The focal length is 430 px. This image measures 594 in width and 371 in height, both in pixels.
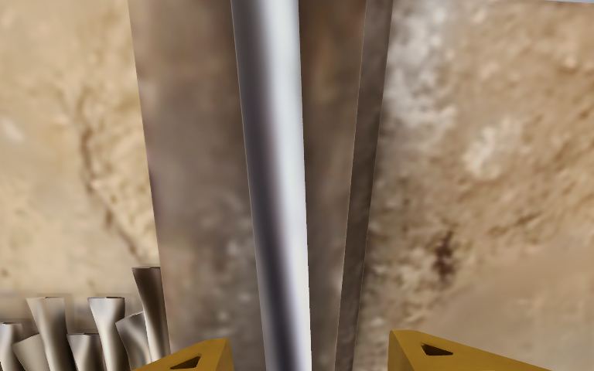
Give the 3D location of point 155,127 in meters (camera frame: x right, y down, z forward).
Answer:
(-0.029, -0.012, 0.086)

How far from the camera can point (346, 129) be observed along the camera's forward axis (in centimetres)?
8.8

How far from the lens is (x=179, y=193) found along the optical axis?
92 millimetres

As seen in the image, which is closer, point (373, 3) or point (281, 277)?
point (281, 277)

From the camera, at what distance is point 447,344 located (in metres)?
0.08

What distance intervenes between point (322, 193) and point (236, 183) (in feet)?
0.06

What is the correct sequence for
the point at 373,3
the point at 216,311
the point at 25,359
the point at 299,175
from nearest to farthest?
the point at 299,175 → the point at 216,311 → the point at 373,3 → the point at 25,359

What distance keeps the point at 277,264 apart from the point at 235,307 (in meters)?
0.03

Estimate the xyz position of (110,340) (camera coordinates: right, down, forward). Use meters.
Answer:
(-0.091, 0.075, 0.208)

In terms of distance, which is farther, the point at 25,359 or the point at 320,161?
the point at 25,359

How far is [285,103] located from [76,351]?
0.20 meters

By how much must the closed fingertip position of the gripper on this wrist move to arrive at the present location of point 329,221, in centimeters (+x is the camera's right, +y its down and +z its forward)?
(0.5, -2.7, 0.6)

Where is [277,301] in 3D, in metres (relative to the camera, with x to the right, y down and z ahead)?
(-0.004, 0.025, 0.092)

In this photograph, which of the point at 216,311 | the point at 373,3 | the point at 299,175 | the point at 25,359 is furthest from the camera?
the point at 25,359

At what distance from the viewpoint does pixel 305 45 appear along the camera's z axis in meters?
0.08

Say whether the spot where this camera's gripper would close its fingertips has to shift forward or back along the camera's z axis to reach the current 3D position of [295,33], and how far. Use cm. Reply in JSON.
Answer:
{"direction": "back", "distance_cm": 1.9}

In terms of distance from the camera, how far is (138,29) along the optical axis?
79mm

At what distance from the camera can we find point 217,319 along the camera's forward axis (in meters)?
0.11

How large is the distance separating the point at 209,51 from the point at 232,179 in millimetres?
27

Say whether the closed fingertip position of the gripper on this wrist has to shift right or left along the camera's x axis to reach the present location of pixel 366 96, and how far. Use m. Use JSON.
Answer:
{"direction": "right", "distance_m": 0.024}

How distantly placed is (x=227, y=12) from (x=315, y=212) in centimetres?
4.5

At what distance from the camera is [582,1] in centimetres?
15.8

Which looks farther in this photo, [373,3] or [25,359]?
[25,359]

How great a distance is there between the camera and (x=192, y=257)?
0.10 metres

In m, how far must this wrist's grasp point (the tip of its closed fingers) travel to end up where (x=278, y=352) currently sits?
0.01

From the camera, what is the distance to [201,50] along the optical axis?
0.08m
